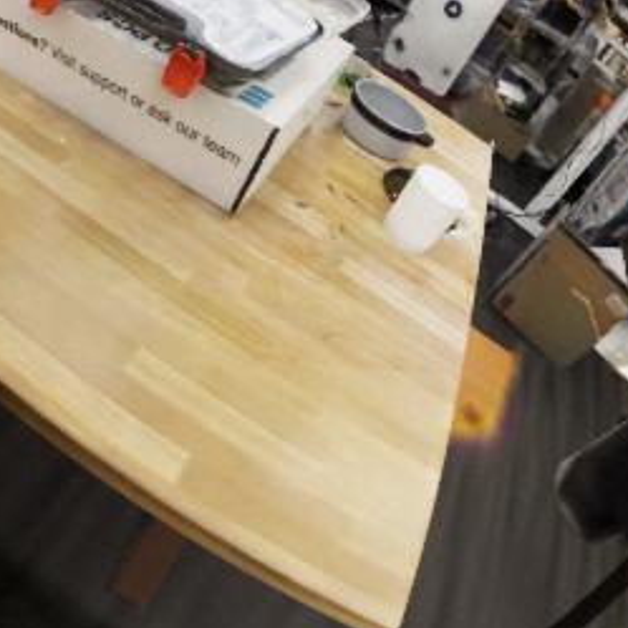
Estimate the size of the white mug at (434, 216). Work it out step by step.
True span ~ 10.2 cm
Opposite edges: (412, 251), (459, 181)
Span in pixels = sqrt((459 - 412)**2 + (251 - 181)**2) = 84 px
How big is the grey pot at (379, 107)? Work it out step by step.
True span ~ 13.4 cm
Opposite edges: (345, 104), (429, 146)
Span in pixels = sqrt((429 - 345)**2 + (146 - 104)**2) = 94 px
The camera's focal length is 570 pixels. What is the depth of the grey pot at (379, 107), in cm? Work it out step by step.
Depth = focal length * true span / span in pixels = 570 * 13.4 / 94 = 81.3 cm
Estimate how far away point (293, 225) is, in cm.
60.7
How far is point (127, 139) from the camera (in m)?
0.575
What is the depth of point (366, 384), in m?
0.492
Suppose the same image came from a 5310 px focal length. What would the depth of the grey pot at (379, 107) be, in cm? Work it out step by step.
Depth = focal length * true span / span in pixels = 5310 * 13.4 / 94 = 757.0 cm
